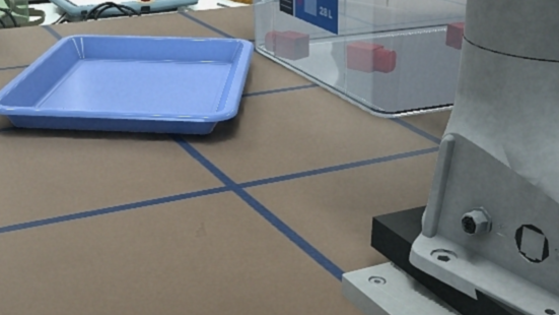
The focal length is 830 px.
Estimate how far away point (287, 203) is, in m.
0.714
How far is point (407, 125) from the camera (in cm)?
89.9
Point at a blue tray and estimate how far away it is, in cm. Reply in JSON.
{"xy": [158, 83], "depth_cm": 104.1}
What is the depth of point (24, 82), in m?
0.964
